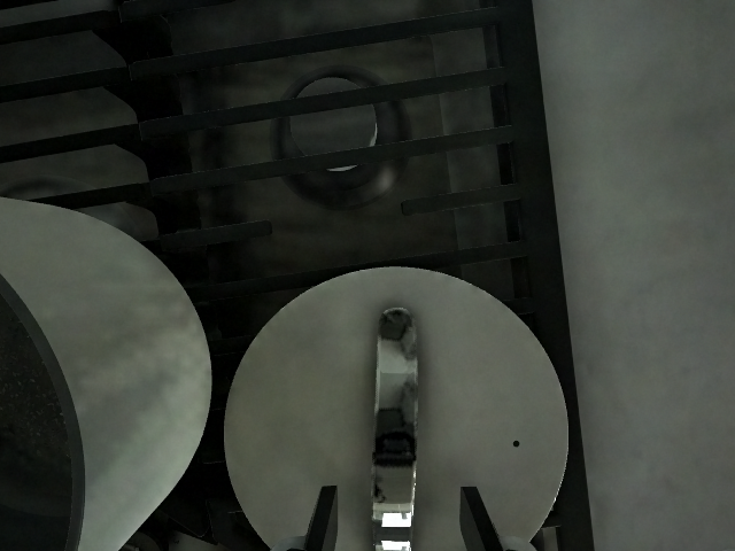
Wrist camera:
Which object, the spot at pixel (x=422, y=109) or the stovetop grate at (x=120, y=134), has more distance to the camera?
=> the spot at pixel (x=422, y=109)
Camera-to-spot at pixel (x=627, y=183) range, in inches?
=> 10.0 inches
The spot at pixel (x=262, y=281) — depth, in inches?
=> 9.0 inches
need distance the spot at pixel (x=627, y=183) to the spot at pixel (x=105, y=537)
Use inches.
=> 13.8 inches
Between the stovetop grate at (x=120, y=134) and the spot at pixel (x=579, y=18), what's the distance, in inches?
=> 12.5 inches
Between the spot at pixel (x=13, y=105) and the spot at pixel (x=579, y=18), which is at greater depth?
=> the spot at pixel (x=13, y=105)
